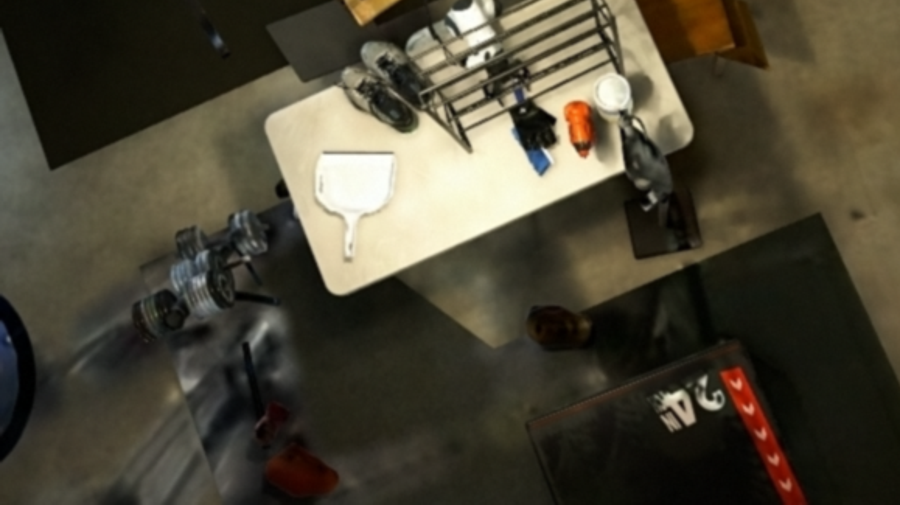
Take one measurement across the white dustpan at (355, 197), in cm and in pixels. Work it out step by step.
Actual size: about 28.1 cm
Endpoints: (355, 152), (355, 240)
Size in the image = 240 - 152 = 88 px
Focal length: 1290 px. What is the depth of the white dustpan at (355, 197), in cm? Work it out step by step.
Distance = focal length * actual size / size in the image = 1290 * 28.1 / 88 = 411.9 cm
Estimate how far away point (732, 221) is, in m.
4.679
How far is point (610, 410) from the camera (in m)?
4.145
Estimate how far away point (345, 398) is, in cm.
474.2
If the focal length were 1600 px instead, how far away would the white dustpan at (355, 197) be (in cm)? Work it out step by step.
Distance = focal length * actual size / size in the image = 1600 * 28.1 / 88 = 510.9 cm
